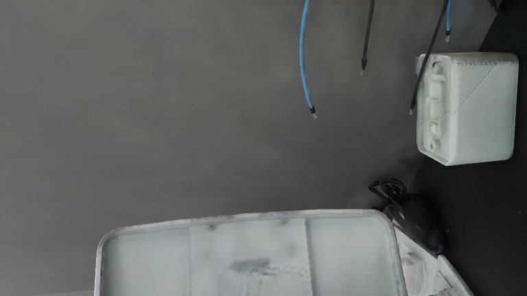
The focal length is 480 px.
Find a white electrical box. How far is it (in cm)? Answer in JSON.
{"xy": [454, 123], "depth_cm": 34.1}
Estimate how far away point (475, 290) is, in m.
0.43
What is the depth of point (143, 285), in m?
0.13
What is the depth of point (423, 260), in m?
0.51
